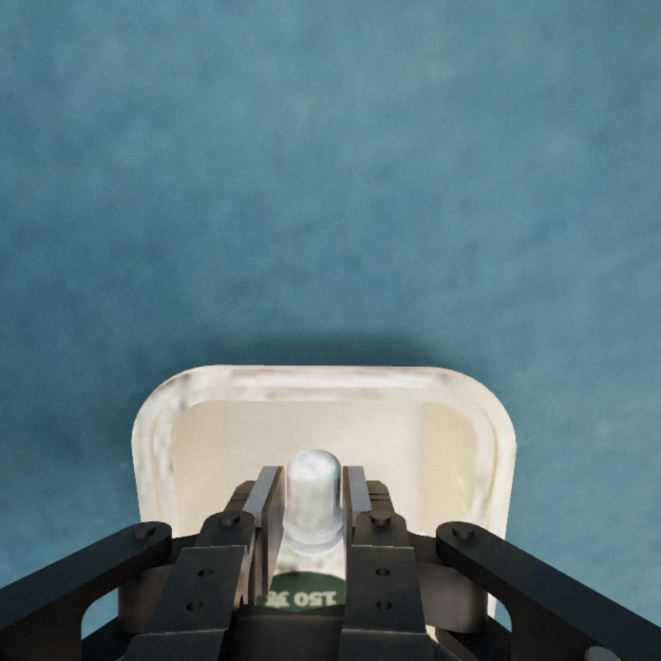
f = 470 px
Farther one, the surface at <141, 606> or the surface at <470, 439>?
Answer:
The surface at <470, 439>
So how far away from us is the surface at <485, 454> in this picture, in m? Roughly is fine.
Answer:
0.16 meters
If you measured straight from the surface at <291, 398> to the surface at <485, 454> with a ruler, what would you get, in m? Roughly is fine.
Answer:
0.07 meters
The surface at <141, 606> to the surface at <366, 548>, how far, in m? Roughly is fine.
Answer:
0.05 meters
Hey, which is nearer the camera, the surface at <415, 519> or the surface at <291, 398>?
Answer:
The surface at <291, 398>
Distance of the surface at <458, 500> from the lens, in m? Roughly is fine.
Answer:
0.18 meters
From the viewpoint of this shot, is the surface at <366, 548> under 0.06 meters away? Return a boolean.
Answer:
False
